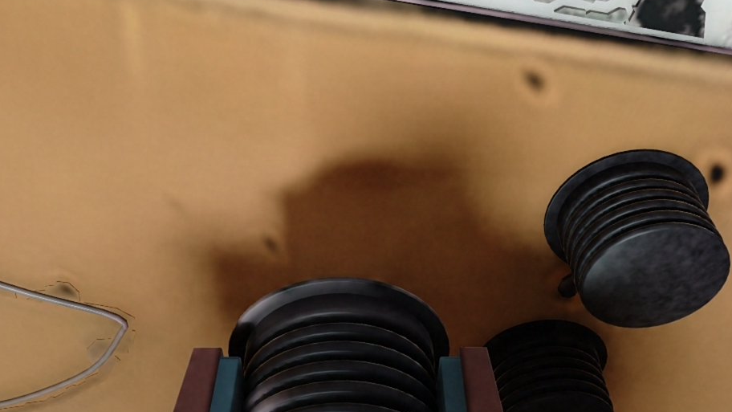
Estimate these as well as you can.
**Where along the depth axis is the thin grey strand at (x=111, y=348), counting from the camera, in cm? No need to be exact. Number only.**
19

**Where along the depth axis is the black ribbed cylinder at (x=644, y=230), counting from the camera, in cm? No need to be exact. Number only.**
14

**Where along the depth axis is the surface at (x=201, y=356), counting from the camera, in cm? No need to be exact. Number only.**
11

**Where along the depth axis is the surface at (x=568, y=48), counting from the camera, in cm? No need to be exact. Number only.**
14

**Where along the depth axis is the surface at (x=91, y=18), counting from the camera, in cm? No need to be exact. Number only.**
13

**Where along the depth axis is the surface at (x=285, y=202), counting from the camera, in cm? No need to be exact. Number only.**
16

